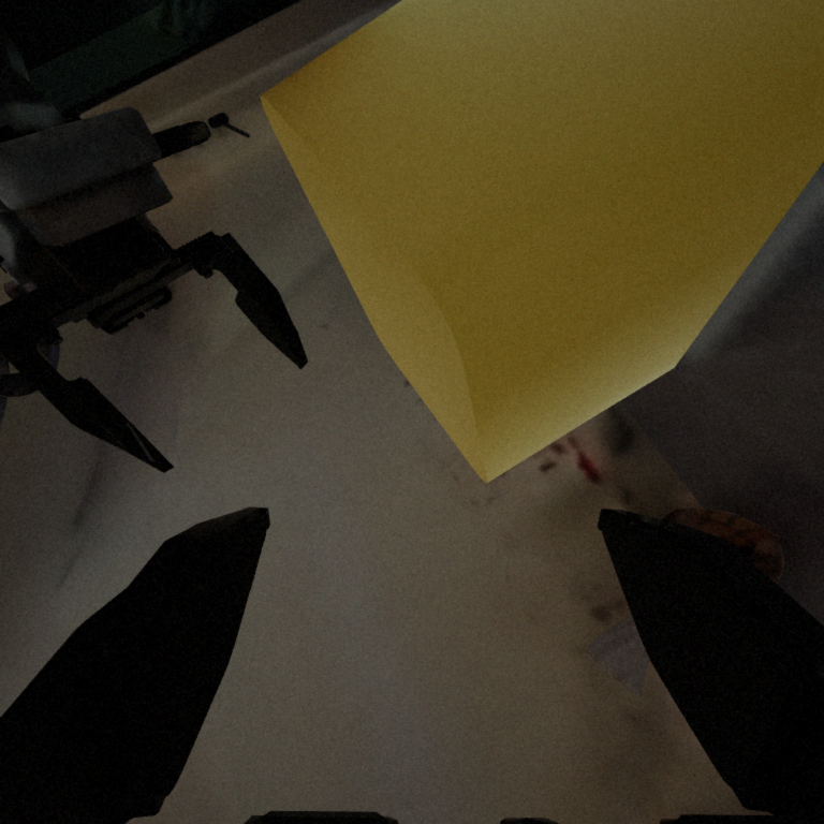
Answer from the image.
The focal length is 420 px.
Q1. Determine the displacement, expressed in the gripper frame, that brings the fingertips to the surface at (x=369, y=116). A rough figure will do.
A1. 2 centimetres left / 10 centimetres up / 7 centimetres forward

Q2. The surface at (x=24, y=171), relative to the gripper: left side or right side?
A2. left

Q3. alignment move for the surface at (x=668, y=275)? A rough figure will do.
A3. 8 centimetres right / 5 centimetres up

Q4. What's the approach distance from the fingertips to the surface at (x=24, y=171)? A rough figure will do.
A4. 5 centimetres

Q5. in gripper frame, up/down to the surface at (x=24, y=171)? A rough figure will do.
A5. 8 centimetres up

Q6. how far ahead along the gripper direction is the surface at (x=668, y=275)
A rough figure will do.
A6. 6 centimetres

